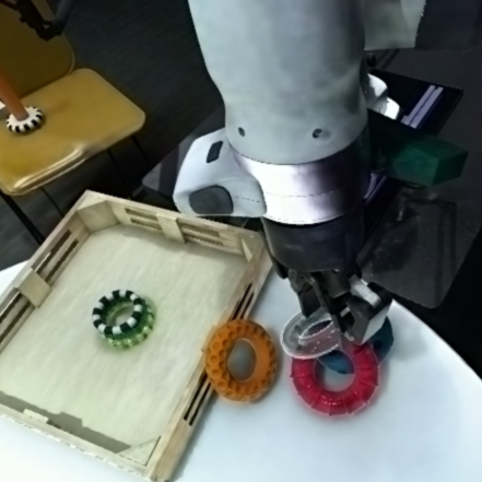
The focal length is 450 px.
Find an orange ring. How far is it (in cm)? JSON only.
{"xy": [261, 384], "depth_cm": 49.1}
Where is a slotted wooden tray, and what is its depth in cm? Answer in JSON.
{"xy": [189, 266], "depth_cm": 61.3}
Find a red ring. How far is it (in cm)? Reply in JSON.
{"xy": [312, 386], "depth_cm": 47.7}
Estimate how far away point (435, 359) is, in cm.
51.3
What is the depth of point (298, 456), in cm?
46.8
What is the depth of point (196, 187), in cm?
29.0
